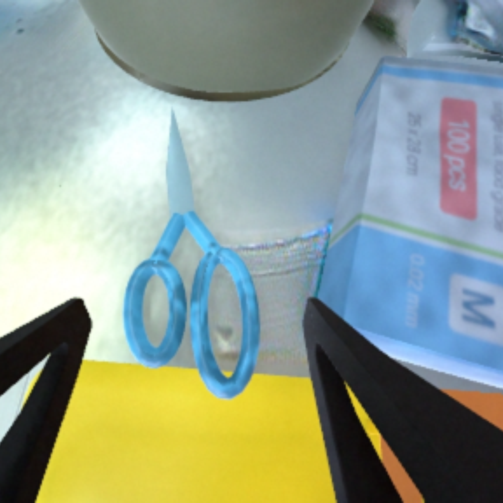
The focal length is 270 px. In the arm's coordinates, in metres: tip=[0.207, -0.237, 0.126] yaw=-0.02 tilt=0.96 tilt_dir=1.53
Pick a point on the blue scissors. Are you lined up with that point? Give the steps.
Blue scissors: pixel (182, 196)
Spot straight below the gripper: (202, 320)
Error right in the picture ~ -0.013 m
Error up in the picture ~ 0.069 m
Picture right, in the arm's axes = (cos(yaw), sin(yaw)) = (cos(-0.02), sin(-0.02)) = (1.000, -0.020)
Picture up, in the arm's axes = (-sin(yaw), cos(yaw)) = (0.020, 1.000)
Move = error right * picture right + error up * picture up = -0.013 * (1.000, -0.020) + 0.069 * (0.020, 1.000) = (-0.012, 0.069) m
Target = tip + move = (0.207, -0.237) + (-0.012, 0.069) = (0.195, -0.168) m
Length of the move = sqrt((-0.012)**2 + 0.069**2) = 0.070 m
Lined up (within 0.02 m)? 0.070 >= 0.02, so no
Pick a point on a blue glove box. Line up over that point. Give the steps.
Blue glove box: pixel (467, 234)
Spot straight below the gripper: (202, 320)
Error right in the picture ~ 0.117 m
Error up in the picture ~ 0.035 m
Picture right, in the arm's axes = (cos(yaw), sin(yaw)) = (cos(-0.02), sin(-0.02)) = (1.000, -0.020)
Picture up, in the arm's axes = (-sin(yaw), cos(yaw)) = (0.020, 1.000)
Move = error right * picture right + error up * picture up = 0.117 * (1.000, -0.020) + 0.035 * (0.020, 1.000) = (0.118, 0.033) m
Target = tip + move = (0.207, -0.237) + (0.118, 0.033) = (0.325, -0.204) m
Length of the move = sqrt(0.118**2 + 0.033**2) = 0.123 m
Lined up already (within 0.02 m)? 0.123 >= 0.02, so no
